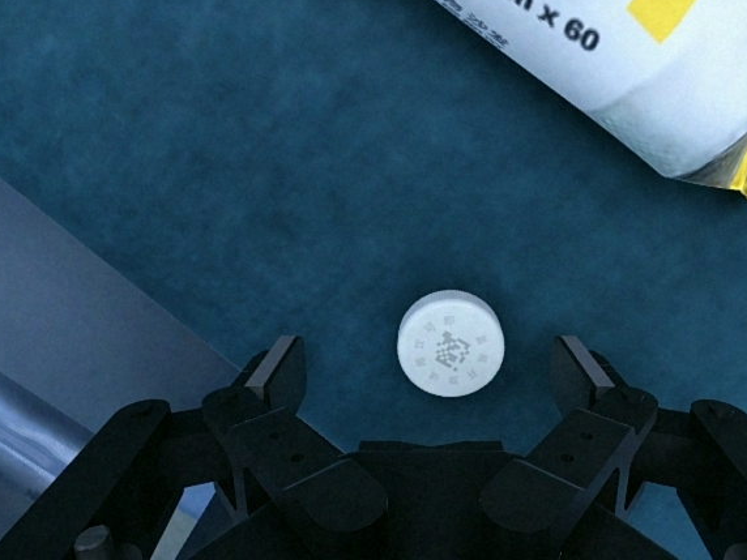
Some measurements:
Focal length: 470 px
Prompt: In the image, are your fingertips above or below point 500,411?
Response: Above.

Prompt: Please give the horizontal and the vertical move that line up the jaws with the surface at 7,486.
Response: Left: 21.9 centimeters; down: 10.0 centimeters.

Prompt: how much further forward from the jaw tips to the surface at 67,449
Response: About 6.7 centimeters.

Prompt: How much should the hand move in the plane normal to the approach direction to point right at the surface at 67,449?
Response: Left: 19.6 centimeters; down: 8.9 centimeters.

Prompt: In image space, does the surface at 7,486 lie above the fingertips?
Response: No.

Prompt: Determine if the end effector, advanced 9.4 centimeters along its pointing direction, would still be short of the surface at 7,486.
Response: No.

